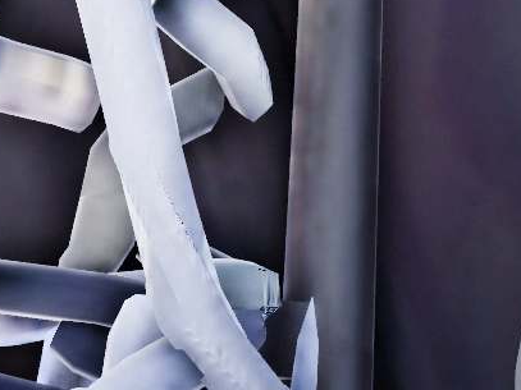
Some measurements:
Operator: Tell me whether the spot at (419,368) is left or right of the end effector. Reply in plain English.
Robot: The spot at (419,368) lies to the gripper's right.
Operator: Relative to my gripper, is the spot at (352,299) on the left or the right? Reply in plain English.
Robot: The spot at (352,299) is positioned to the gripper's right.
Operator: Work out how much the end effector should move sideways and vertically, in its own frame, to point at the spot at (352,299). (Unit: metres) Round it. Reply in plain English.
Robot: In gripper coordinates, pointing the fingers straight at the spot at (352,299) calls for a shift of 0.02 m to the right and 0.02 m down.
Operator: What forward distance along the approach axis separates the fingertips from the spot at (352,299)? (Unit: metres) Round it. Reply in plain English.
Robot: The axial distance from the jaws to the spot at (352,299) is 0.03 m.
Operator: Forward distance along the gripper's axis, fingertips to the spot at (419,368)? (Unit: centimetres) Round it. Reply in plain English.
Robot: For the fingertips to be even with the spot at (419,368), the arm must advance 3 cm.
